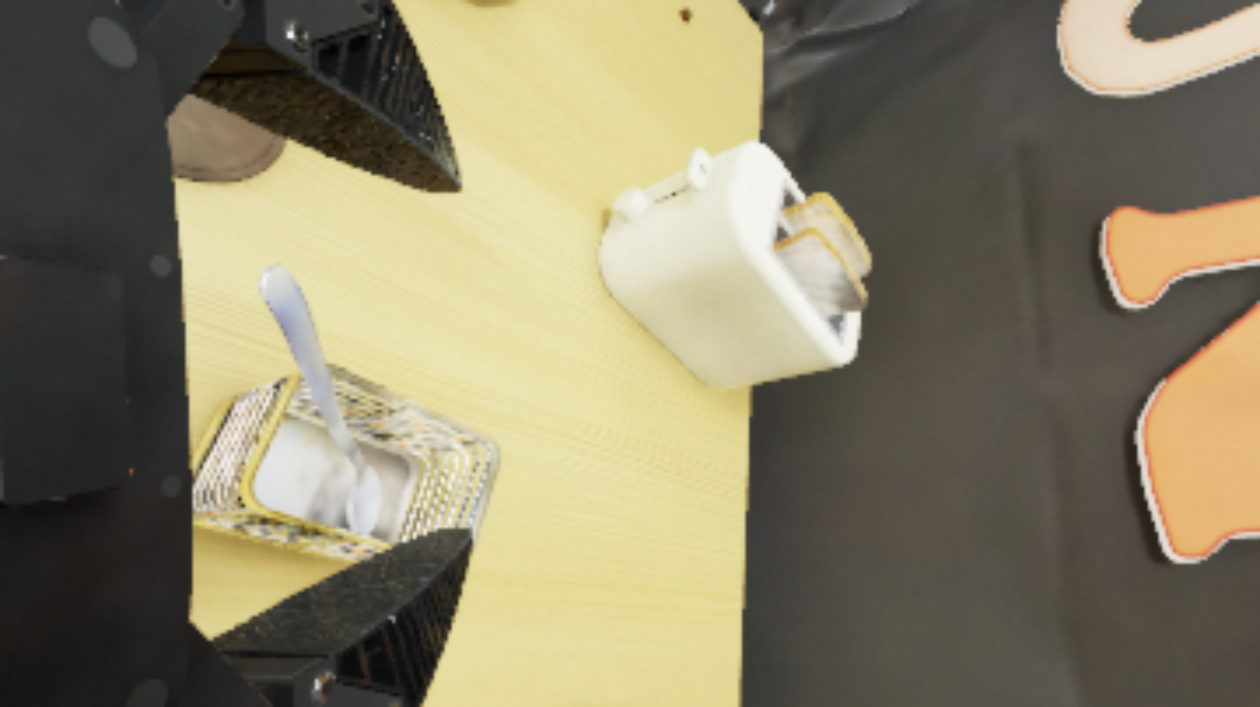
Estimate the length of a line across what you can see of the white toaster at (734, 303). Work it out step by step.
True size ≈ 22.5 cm
Edges: (672, 175), (772, 381)
Size in the image = √((772 − 672)² + (381 − 175)²) = 229 px
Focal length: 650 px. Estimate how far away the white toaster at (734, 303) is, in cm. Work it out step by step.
Distance from the camera = focal length × true size ÷ size in the image = 650 × 22.5 ÷ 229 = 63.9 cm
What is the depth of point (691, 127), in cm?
78.2
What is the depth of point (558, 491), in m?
0.527
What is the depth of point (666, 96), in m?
0.751
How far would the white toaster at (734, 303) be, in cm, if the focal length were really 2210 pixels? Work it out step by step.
Distance from the camera = focal length × true size ÷ size in the image = 2210 × 22.5 ÷ 229 = 217.1 cm
